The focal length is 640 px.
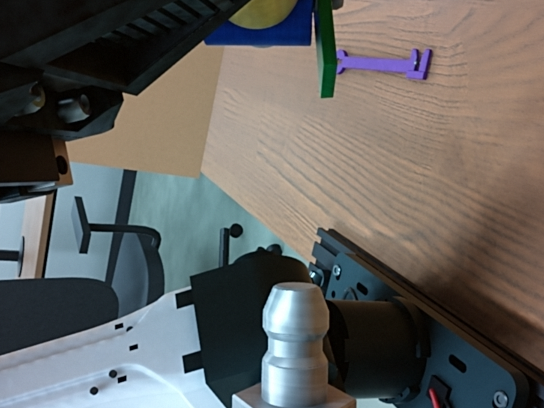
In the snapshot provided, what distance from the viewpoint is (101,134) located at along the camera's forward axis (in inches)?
33.56

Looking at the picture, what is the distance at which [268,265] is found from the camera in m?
0.363

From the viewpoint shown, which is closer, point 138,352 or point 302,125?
point 138,352

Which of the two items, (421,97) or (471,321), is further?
(421,97)

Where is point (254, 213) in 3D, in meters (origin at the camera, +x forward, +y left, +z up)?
(0.738, 0.020, -0.011)

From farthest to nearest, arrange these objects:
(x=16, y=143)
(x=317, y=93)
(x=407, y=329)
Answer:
1. (x=317, y=93)
2. (x=407, y=329)
3. (x=16, y=143)

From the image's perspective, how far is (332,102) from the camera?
60.2 cm

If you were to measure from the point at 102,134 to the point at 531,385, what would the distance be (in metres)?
0.653

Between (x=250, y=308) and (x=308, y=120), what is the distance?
1.085 feet

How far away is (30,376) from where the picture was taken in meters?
0.356

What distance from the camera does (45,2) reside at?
0.120 m

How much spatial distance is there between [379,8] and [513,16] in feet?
0.522

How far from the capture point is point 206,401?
1.154 feet

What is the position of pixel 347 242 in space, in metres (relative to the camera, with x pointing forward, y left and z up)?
(0.548, -0.065, -0.033)

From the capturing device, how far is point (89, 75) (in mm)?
146

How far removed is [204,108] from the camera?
0.893 m

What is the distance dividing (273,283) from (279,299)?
27.3 cm
